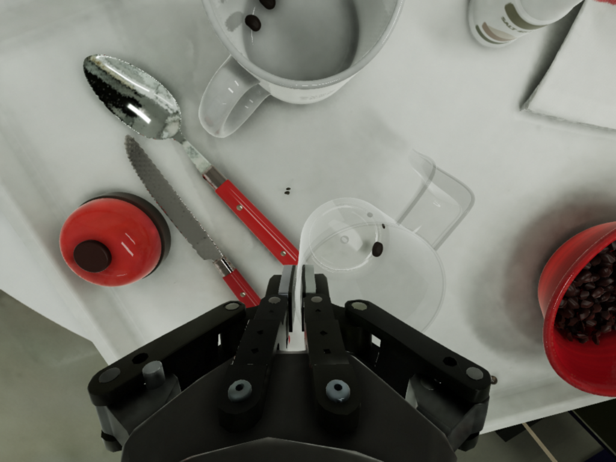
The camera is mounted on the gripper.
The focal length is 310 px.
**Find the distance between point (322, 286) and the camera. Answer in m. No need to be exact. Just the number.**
0.16

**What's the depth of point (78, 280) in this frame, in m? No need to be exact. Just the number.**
0.24

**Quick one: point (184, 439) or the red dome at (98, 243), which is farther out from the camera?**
red dome at (98, 243)

